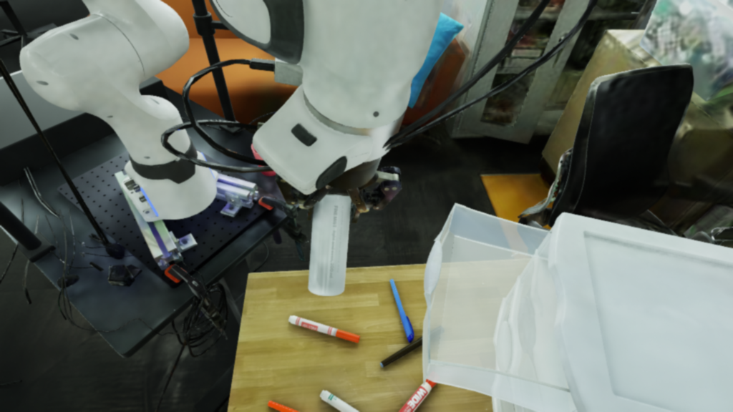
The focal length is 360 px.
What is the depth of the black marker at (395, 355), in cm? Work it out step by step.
Physical span ≈ 8.6 cm
Endpoints: (380, 365), (420, 341)
Span in the image = √((420 − 380)² + (365 − 341)²) = 47 px
Depth = focal length × physical span / span in the image = 360 × 8.6 / 47 = 65.9 cm
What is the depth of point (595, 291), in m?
0.435
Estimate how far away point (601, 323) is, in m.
0.407
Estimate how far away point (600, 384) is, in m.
0.358
